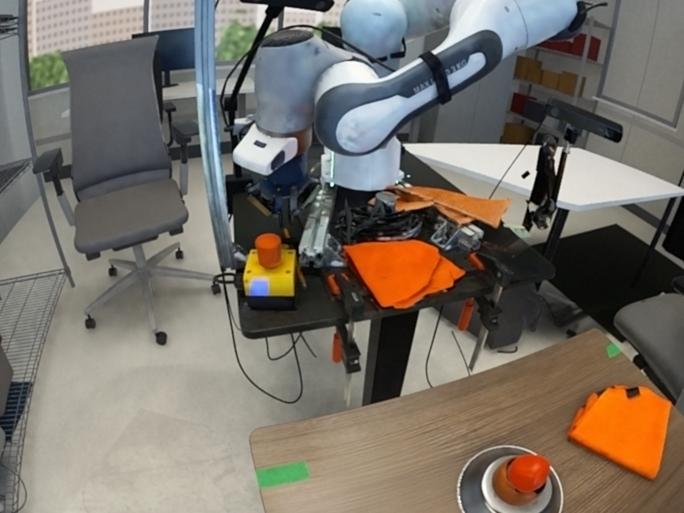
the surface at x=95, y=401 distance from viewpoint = 1121 mm.
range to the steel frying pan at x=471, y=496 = 331 mm.
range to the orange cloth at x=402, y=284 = 568 mm.
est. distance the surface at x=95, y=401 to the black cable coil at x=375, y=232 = 1260 mm.
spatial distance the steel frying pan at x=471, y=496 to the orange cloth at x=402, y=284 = 329 mm.
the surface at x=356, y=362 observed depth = 551 mm.
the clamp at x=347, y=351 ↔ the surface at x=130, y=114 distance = 1455 mm.
